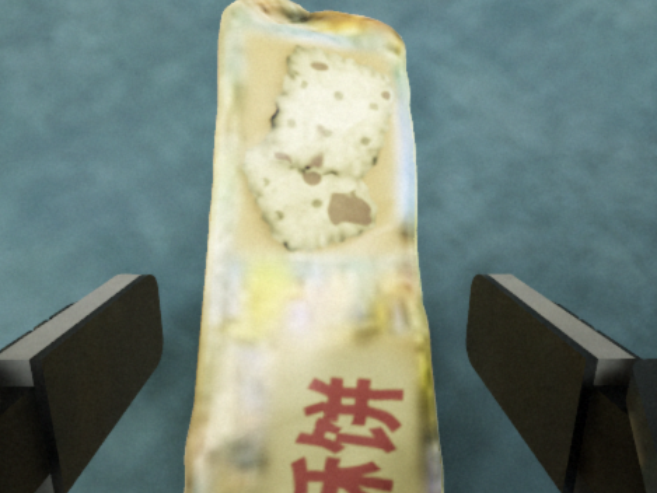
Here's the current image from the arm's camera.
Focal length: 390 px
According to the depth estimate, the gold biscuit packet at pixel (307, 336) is 7.4 cm from the camera.
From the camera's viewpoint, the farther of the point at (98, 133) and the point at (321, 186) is the point at (98, 133).
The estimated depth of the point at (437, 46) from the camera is 16.1 cm.
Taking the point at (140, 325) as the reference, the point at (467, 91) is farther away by 7.7 cm.
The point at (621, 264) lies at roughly 14.1 cm from the camera.
